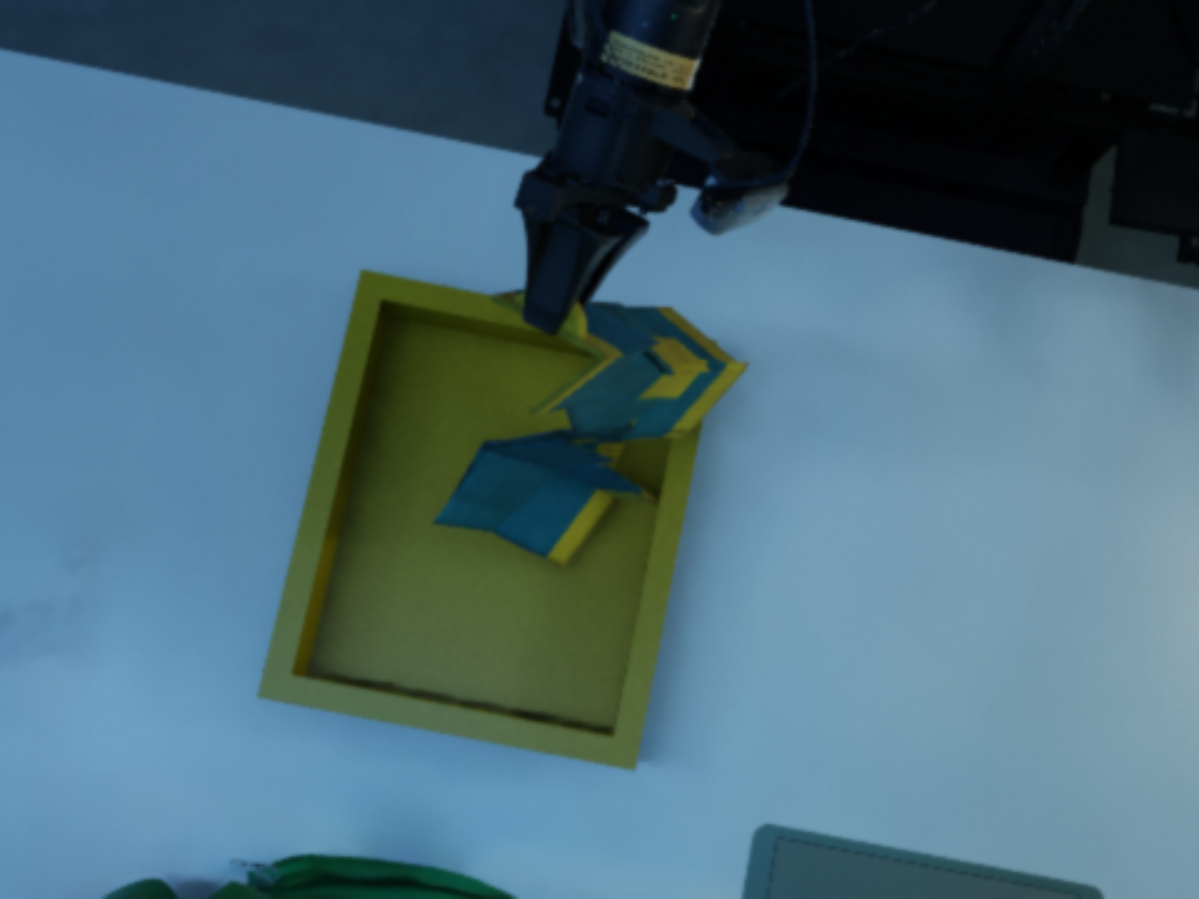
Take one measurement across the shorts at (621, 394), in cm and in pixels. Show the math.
True span ≈ 23.1 cm
Endpoints: (520, 546), (676, 312)
Apparent span = √((676 − 520)² + (546 − 312)²) = 281 px
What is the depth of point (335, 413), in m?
1.132
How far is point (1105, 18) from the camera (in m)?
1.341
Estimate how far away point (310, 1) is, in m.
2.043
